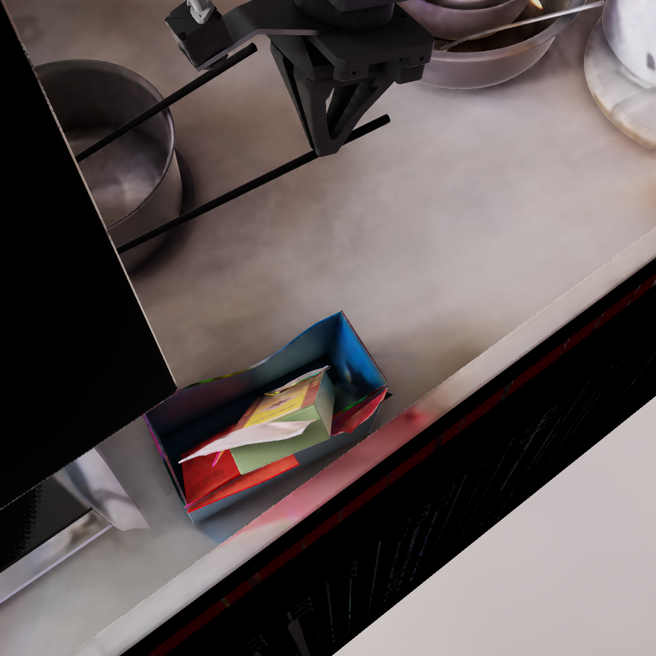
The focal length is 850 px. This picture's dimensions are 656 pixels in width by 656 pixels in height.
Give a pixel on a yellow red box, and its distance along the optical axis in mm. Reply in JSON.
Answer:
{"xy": [314, 400], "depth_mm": 448}

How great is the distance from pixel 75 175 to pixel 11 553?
43.1 cm

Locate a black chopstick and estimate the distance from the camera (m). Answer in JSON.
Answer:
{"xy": [220, 200], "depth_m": 0.545}

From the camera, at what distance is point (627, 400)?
121.5 cm

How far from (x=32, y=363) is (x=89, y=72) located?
1.560 ft

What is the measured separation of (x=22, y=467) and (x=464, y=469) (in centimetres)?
55.7

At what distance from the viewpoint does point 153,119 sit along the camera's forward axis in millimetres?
651

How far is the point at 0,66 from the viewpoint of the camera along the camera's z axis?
14.8 centimetres

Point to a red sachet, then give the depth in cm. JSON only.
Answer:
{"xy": [365, 410], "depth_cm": 50.4}

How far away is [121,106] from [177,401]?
25.9 cm

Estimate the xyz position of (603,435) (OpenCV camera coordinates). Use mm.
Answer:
(456, 177, 1398)

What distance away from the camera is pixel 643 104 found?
0.685m

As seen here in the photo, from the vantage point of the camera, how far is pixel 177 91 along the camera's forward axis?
59.8 cm

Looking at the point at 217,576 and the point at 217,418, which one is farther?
the point at 217,418

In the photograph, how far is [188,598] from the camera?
0.497m

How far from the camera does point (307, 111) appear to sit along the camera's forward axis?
1.691 feet

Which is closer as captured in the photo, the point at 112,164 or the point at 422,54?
the point at 422,54

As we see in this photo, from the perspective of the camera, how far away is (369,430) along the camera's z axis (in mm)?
578

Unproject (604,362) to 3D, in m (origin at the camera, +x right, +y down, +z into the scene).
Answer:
(0.266, 0.033, 0.814)

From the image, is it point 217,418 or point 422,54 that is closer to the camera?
point 422,54

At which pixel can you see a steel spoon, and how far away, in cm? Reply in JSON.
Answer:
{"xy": [438, 47], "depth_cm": 72.5}
